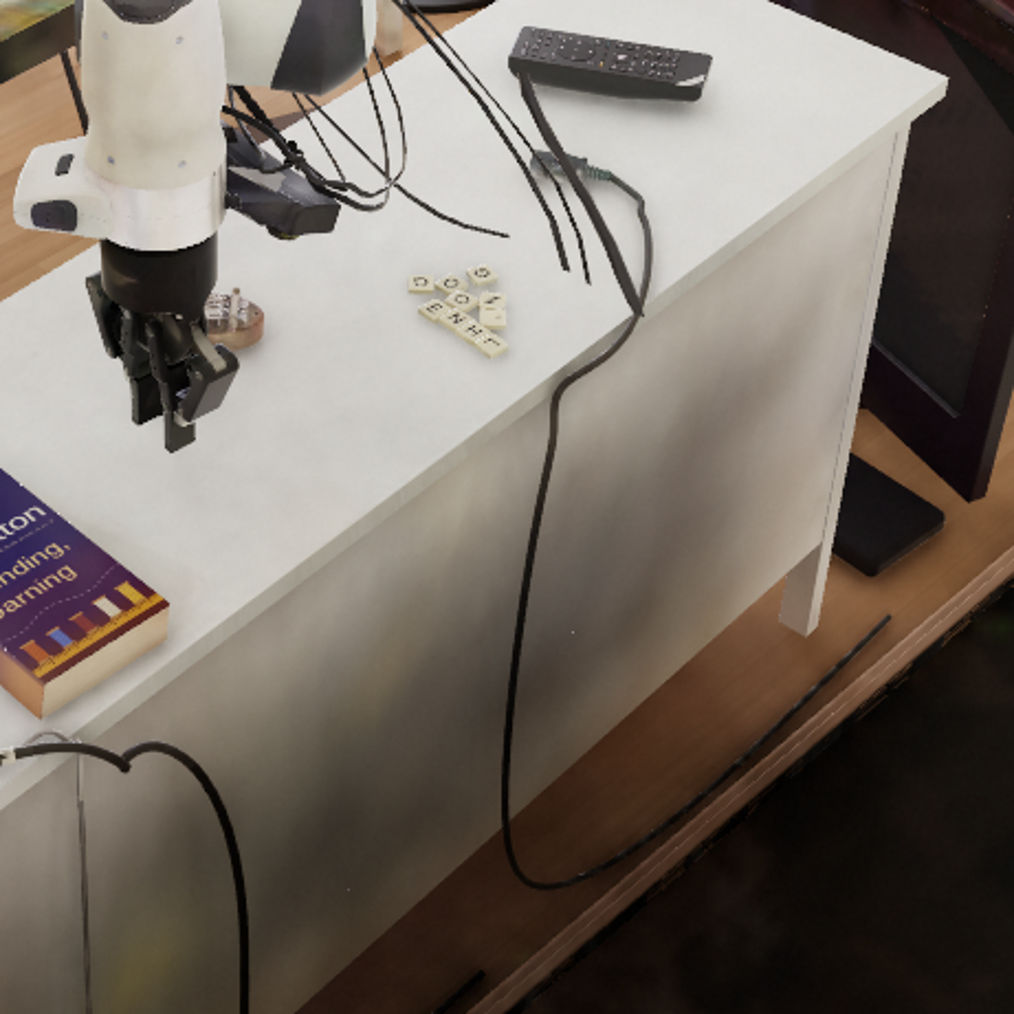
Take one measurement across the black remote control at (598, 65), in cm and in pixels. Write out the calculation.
True size ≈ 16.2 cm
Edges: (510, 52), (705, 82)
Size in the image = √((705 - 510)² + (82 - 52)²) = 197 px
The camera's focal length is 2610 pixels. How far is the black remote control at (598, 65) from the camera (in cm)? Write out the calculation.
Distance = focal length × true size / size in the image = 2610 × 16.2 / 197 = 214.6 cm
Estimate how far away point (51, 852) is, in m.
1.666
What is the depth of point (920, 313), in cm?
261.3
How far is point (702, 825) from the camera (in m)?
2.323
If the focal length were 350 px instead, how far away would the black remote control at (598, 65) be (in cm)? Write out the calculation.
Distance = focal length × true size / size in the image = 350 × 16.2 / 197 = 28.8 cm
